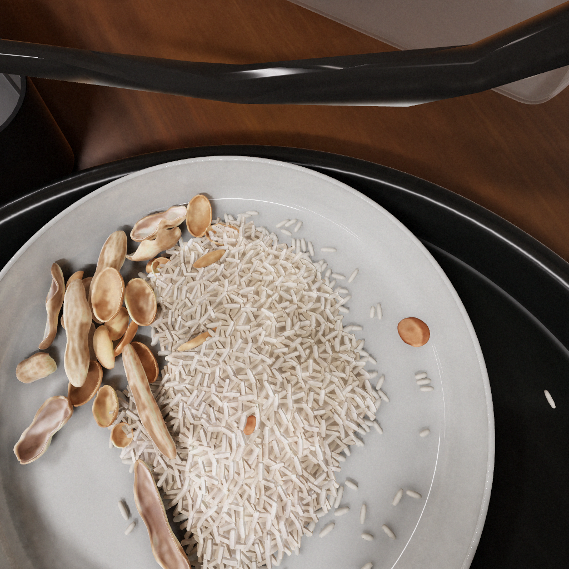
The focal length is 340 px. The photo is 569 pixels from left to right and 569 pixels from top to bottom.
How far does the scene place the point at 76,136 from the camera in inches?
6.74

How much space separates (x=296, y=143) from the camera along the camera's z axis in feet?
0.562

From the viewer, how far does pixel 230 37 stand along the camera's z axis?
0.615ft

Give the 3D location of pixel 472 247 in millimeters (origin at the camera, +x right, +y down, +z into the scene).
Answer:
(79, -16, 143)

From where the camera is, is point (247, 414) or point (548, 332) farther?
point (548, 332)

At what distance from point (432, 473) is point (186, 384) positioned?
9.6 cm

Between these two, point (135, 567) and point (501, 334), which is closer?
point (135, 567)

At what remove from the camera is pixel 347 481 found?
0.125 metres

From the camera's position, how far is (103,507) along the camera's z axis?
0.406 feet

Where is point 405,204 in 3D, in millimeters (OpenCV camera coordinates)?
(51, -34, 143)

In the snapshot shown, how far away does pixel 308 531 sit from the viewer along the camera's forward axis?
12.0 cm

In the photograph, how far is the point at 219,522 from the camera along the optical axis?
11.6 cm

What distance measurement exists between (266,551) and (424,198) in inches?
5.59

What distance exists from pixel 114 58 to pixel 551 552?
198 mm

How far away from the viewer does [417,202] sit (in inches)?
5.53

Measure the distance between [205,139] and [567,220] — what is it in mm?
179

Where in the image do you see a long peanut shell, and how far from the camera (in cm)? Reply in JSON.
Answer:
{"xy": [150, 408], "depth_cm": 12.1}

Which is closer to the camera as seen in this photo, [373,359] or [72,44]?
[373,359]
